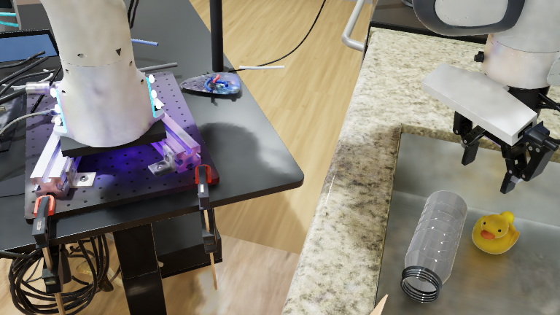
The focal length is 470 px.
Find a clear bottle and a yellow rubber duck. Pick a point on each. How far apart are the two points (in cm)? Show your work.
Clear bottle: at (429, 251), depth ≈ 69.0 cm
Yellow rubber duck: at (495, 241), depth ≈ 75.5 cm
Gap across the image ≈ 12.7 cm
Depth gap = 75.5 - 69.0 = 6.5 cm
Distance = √(gap across the image² + depth gap²) = √(12.7² + 6.5²) = 14.3 cm
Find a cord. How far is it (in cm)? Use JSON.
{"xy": [33, 65], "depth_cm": 93.4}
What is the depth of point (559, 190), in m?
0.785
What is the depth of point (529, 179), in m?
0.600
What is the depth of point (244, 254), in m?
1.639
